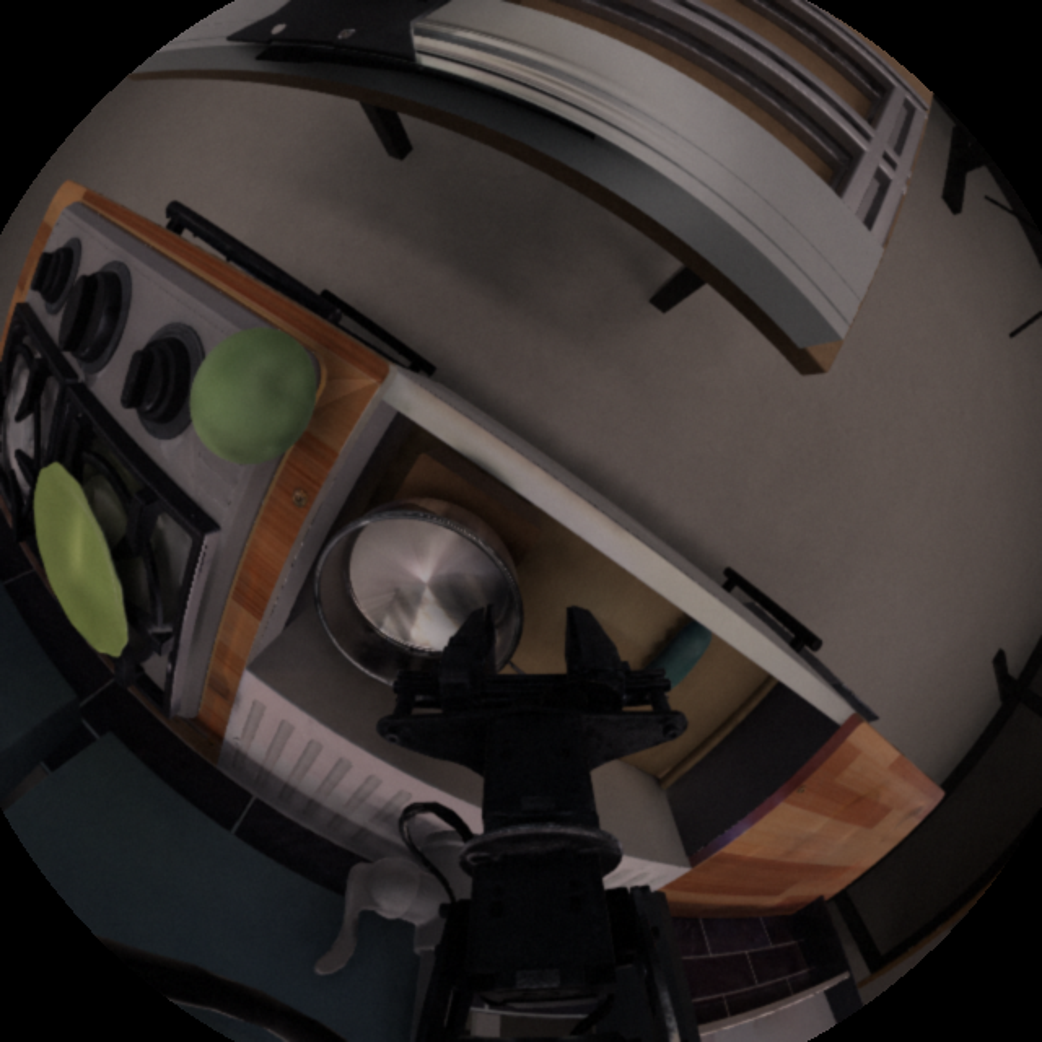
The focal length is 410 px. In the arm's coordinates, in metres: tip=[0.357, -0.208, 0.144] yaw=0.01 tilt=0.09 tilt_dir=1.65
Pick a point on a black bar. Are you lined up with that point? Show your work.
Black bar: pixel (324, 302)
Going straight down, the gripper lands at: (528, 572)
Offset right in the picture: about -0.108 m
Offset up in the picture: about 0.158 m
Picture right, in the arm's axes = (cos(yaw), sin(yaw)) = (cos(0.01), sin(0.01)) = (1.000, 0.010)
Picture up, in the arm's axes = (-sin(yaw), cos(yaw)) = (-0.010, 1.000)
Move = offset right * picture right + offset up * picture up = -0.108 * (1.000, 0.010) + 0.158 * (-0.010, 1.000) = (-0.110, 0.157) m
New position = tip + move = (0.357, -0.208) + (-0.110, 0.157) = (0.247, -0.051) m
Length of the move = sqrt((-0.110)^2 + 0.157^2) = 0.192 m
Lined up (within 0.02 m)? 0.192 >= 0.02, so no
